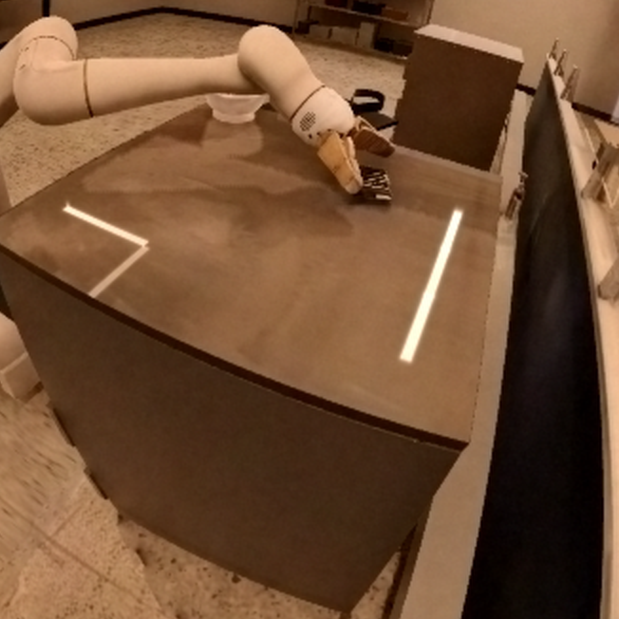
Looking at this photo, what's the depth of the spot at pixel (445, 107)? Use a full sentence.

In camera coordinates, the spot at pixel (445, 107) has a depth of 7.4 ft.

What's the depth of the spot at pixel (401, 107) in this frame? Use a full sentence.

The depth of the spot at pixel (401, 107) is 7.7 ft.

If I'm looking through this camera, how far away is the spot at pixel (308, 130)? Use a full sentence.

The spot at pixel (308, 130) is at a depth of 2.1 ft.

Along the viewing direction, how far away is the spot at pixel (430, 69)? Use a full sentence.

The distance from the camera to the spot at pixel (430, 69) comes out to 7.1 ft.

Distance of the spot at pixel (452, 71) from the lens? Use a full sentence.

In camera coordinates, the spot at pixel (452, 71) has a depth of 6.9 ft.

